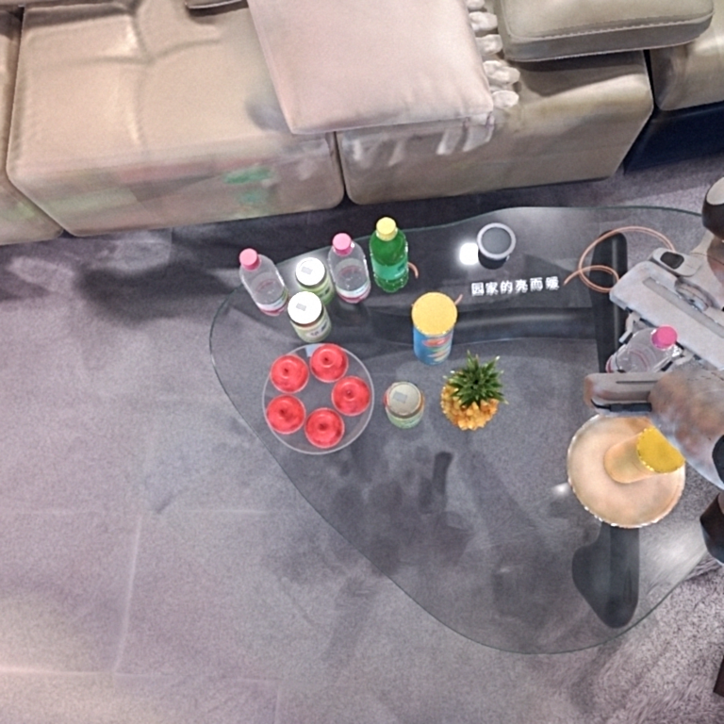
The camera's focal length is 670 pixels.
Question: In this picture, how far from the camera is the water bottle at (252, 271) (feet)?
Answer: 3.7 feet

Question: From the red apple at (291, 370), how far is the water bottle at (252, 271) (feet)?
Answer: 0.6 feet

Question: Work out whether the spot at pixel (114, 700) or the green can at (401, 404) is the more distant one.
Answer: The spot at pixel (114, 700)

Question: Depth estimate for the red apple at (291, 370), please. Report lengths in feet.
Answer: 4.0 feet

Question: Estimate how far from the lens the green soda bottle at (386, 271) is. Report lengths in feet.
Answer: 3.9 feet

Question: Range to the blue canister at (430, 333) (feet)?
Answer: 3.5 feet

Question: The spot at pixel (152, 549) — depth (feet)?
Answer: 5.2 feet

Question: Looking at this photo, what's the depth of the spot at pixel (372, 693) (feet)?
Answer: 4.8 feet

